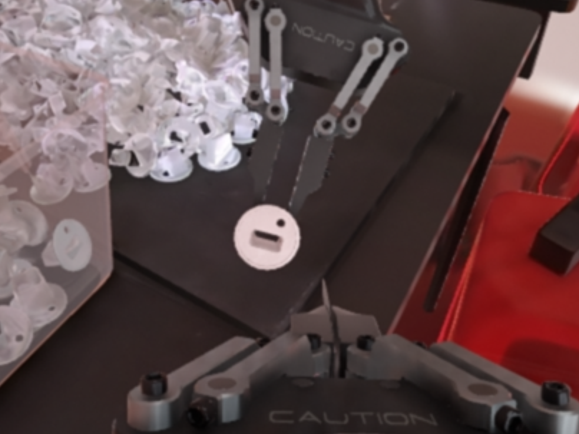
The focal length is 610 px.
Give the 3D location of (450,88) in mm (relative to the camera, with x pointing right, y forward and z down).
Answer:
(152, 570, -122)

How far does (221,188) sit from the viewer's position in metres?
0.46

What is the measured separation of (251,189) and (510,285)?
45.0cm

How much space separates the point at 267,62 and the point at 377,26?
0.200ft

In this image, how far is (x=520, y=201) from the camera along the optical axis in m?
0.89

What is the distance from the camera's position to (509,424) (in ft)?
0.38

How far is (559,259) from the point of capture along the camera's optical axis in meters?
0.77

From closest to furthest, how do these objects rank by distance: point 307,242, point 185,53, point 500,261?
point 307,242 < point 185,53 < point 500,261

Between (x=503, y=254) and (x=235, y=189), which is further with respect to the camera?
(x=503, y=254)

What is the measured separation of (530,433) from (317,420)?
4.1cm

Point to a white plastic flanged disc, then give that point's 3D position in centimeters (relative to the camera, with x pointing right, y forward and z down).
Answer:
(265, 259), at (-1.2, 31.5, 2.2)

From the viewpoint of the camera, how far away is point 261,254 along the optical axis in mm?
315

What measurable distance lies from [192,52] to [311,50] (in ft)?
0.76

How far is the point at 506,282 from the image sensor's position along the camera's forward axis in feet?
2.53

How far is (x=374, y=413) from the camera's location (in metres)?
0.12

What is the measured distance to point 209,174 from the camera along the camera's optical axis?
1.552 ft

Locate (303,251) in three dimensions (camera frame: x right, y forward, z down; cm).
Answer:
(0.9, 41.2, 2.3)

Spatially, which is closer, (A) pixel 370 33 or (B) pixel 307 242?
(A) pixel 370 33
